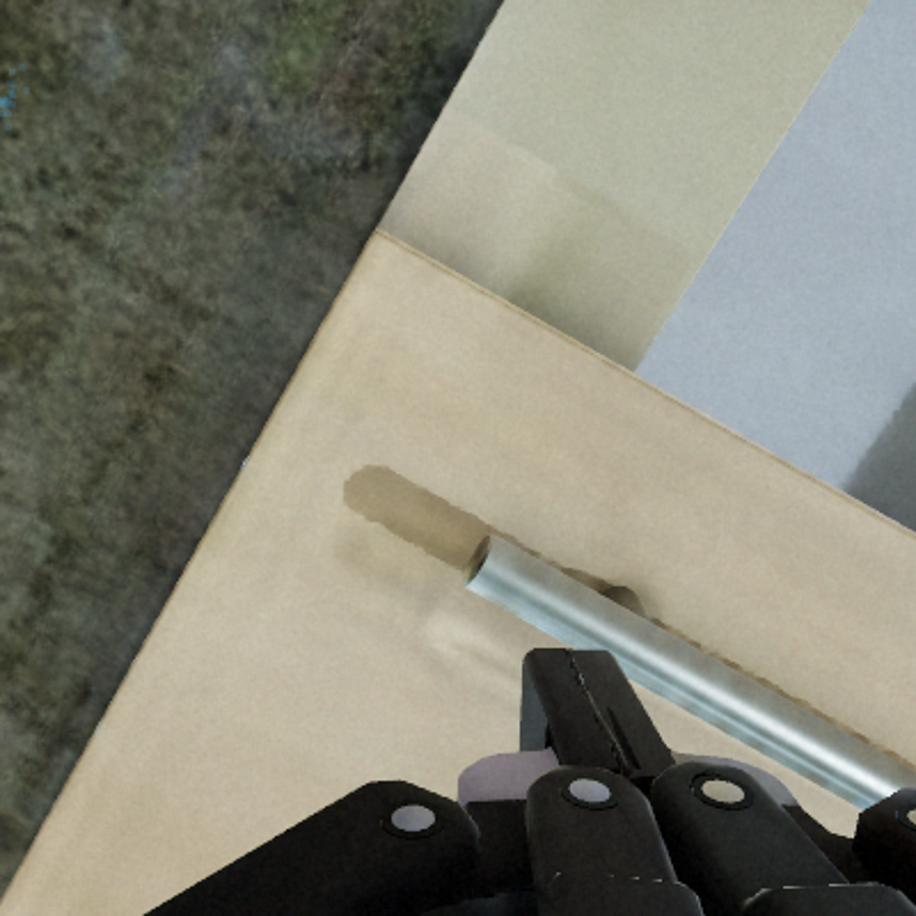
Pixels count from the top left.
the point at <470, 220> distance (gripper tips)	13.9 centimeters
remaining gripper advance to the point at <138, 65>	41.3 centimeters
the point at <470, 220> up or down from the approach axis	up
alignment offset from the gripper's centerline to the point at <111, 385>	13.7 centimeters to the left, 3.2 centimeters down
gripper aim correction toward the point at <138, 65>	12.0 centimeters to the left, 11.3 centimeters up
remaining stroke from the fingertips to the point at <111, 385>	41.1 centimeters
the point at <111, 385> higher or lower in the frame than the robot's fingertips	higher
